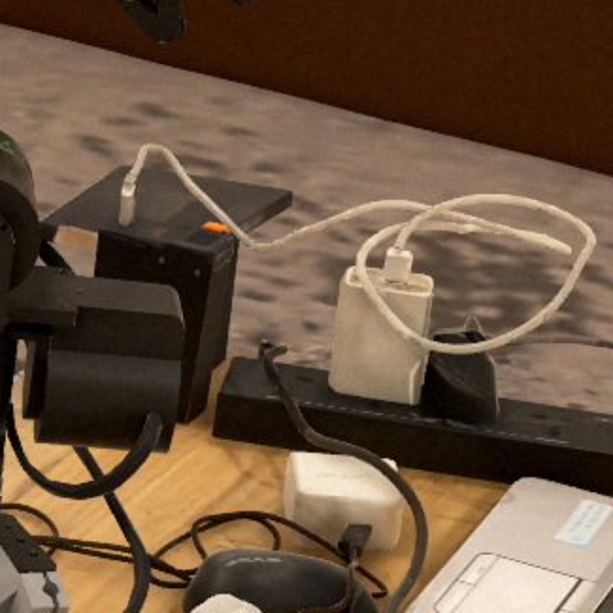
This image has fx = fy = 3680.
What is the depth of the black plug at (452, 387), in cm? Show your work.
Actual span ≈ 4.3 cm
Edge pixels: (422, 387), (496, 387)
Apparent span = 496 - 422 = 74 px
Distance = focal length · actual span / apparent span = 3680 · 4.3 / 74 = 213.8 cm
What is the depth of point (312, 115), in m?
3.31
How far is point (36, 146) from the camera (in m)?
3.16
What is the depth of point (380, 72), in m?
3.32
